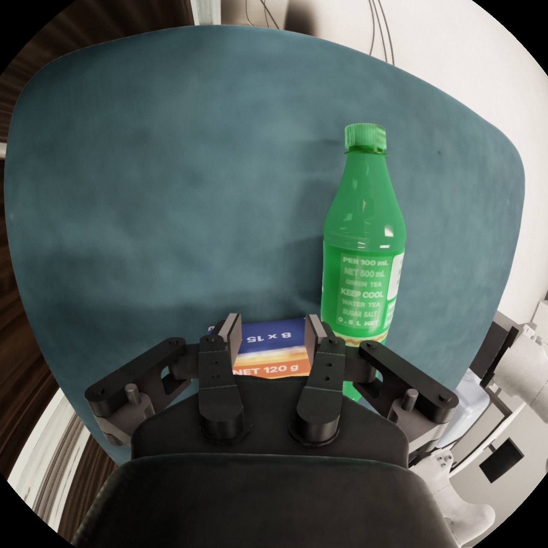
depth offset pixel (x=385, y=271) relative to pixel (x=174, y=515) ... 5 inches
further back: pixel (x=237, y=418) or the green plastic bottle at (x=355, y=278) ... the green plastic bottle at (x=355, y=278)
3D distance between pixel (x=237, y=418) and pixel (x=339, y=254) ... 5 inches
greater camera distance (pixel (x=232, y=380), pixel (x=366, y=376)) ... pixel (x=366, y=376)
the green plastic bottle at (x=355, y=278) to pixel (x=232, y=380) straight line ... 4 inches
